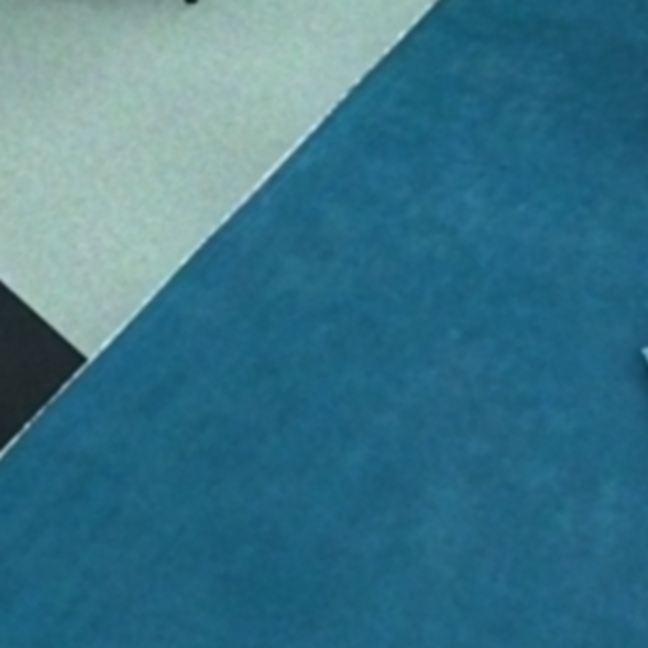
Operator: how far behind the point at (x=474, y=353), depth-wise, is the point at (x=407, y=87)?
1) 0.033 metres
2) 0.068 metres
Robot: 2)
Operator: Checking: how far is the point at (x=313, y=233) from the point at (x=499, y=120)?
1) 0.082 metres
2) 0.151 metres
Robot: 1)
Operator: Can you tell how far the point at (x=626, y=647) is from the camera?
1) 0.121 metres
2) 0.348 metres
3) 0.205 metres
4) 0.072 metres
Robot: 1)
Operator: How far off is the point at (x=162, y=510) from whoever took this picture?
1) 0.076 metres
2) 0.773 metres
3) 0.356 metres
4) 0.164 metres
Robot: 4)
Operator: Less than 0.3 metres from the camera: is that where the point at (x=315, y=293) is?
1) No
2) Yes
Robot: 2)
